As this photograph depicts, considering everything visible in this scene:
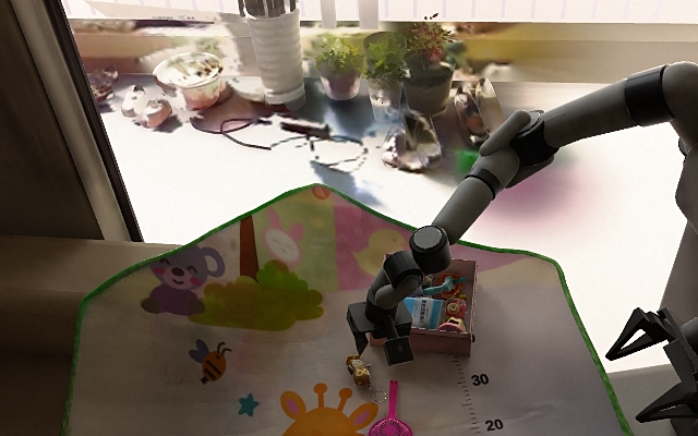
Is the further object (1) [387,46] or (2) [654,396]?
(1) [387,46]

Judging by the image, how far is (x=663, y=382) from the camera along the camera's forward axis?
1728 millimetres

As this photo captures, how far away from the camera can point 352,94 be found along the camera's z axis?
10.357 feet

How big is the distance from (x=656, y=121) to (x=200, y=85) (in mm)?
2227

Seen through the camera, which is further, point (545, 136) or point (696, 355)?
point (545, 136)

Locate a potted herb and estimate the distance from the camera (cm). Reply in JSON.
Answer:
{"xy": [336, 65], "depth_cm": 307.2}

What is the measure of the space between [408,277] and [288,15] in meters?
1.86

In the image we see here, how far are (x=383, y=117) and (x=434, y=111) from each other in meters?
0.20

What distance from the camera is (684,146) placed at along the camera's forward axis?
48.05 inches

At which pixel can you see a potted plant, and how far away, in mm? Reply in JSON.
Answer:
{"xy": [431, 77], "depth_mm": 2824}

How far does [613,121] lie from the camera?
1.20 m

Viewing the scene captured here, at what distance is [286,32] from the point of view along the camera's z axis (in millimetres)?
2868

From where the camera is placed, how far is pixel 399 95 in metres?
2.93

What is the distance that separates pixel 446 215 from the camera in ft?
4.07

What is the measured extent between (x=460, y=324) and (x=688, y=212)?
0.49m

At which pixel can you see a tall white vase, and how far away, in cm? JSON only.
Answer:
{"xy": [284, 70], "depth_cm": 298.3}

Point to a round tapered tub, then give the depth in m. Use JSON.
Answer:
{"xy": [200, 89], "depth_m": 3.091}

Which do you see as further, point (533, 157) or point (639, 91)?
point (533, 157)

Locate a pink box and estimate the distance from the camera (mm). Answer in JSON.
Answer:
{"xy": [461, 349], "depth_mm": 1447}

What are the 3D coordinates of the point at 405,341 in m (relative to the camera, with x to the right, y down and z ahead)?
(0.094, 0.207, 1.245)

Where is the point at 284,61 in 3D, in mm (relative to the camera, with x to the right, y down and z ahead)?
(-258, -623, 2956)

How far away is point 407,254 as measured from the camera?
124.5 centimetres
